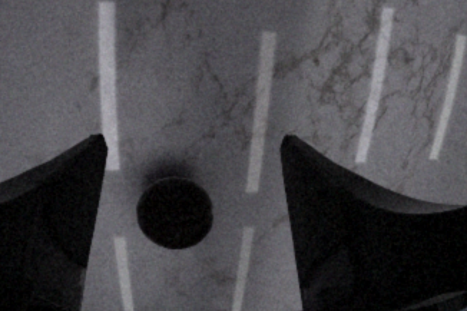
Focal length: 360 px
The estimated width of the black fake fruit at (175, 218) is 5.6 cm.
The camera depth at the black fake fruit at (175, 218) is 24.3 cm.
